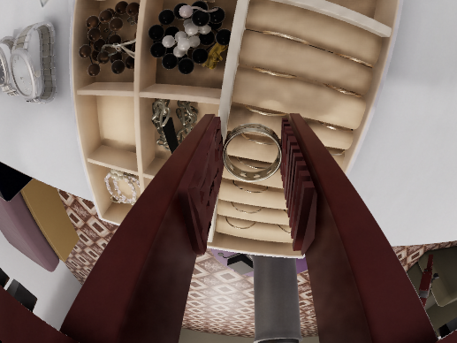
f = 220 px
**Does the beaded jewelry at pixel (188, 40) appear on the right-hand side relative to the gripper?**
nope

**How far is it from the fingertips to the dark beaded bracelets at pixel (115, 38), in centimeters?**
8.7 centimeters in a straight line.

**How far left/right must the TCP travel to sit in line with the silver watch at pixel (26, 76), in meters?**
0.137 meters to the left.

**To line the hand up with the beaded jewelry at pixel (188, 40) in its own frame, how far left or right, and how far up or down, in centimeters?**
Move the gripper 2.7 centimeters to the left and 3.9 centimeters up.

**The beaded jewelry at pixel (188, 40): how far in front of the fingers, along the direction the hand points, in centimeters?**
About 1.8 centimeters, forward only.

